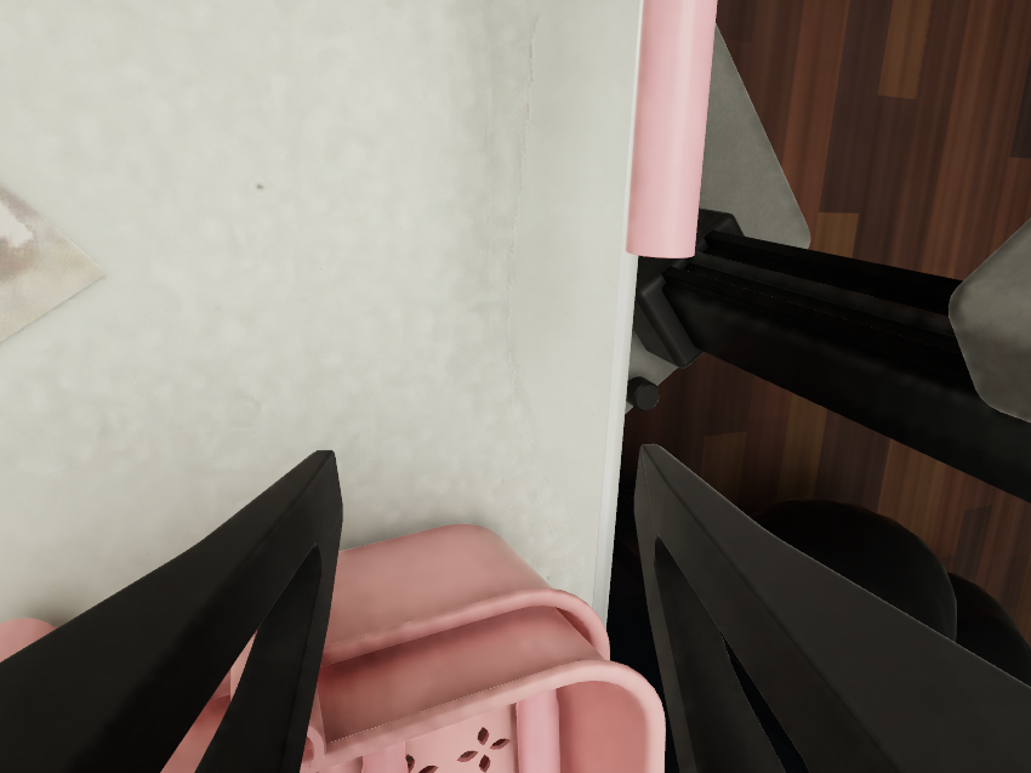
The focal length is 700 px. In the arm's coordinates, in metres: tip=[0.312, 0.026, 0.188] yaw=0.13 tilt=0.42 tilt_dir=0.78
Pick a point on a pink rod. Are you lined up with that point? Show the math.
Pink rod: pixel (650, 221)
Where the gripper would land: (346, 285)
Offset right in the image: about 0.055 m
Offset up in the image: about 0.035 m
Image right, in the arm's axes = (cos(yaw), sin(yaw)) = (cos(0.13), sin(0.13)) = (0.992, 0.130)
Image up, in the arm's axes = (-sin(yaw), cos(yaw)) = (-0.130, 0.992)
Move = offset right * image right + offset up * image up = 0.055 * (0.992, 0.130) + 0.035 * (-0.130, 0.992) = (0.050, 0.042) m
New position = tip + move = (0.312, 0.026) + (0.050, 0.042) = (0.362, 0.068) m
Length of the move = sqrt(0.050^2 + 0.042^2) = 0.065 m
Lined up (within 0.02 m)? 0.065 >= 0.02, so no
